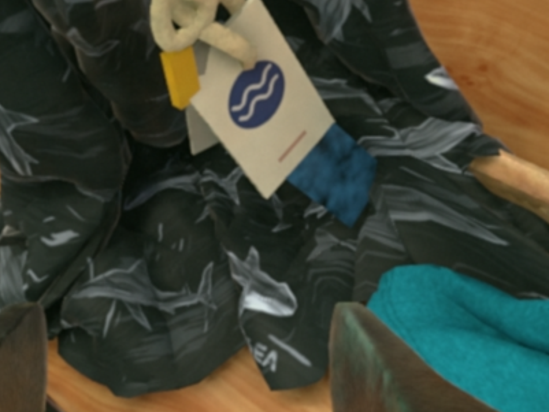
The z-distance from the camera to point 456,73 is five hundred twenty-nine millimetres.
Point 154,158 has a depth from the camera of five hundred forty-nine millimetres.
Of point 180,188 and point 323,159, the one with the larger depth is point 180,188.
